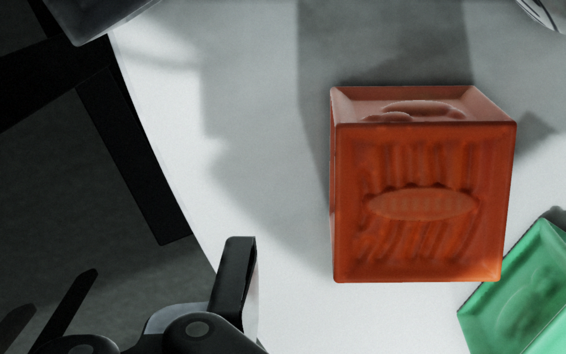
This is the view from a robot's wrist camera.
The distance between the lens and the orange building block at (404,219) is 0.206 m.
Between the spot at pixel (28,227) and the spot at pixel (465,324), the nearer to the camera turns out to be the spot at pixel (465,324).
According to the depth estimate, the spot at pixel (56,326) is 0.376 m from the camera.
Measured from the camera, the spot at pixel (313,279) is 0.274 m away.
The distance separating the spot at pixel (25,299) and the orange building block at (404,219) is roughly 1.068 m.
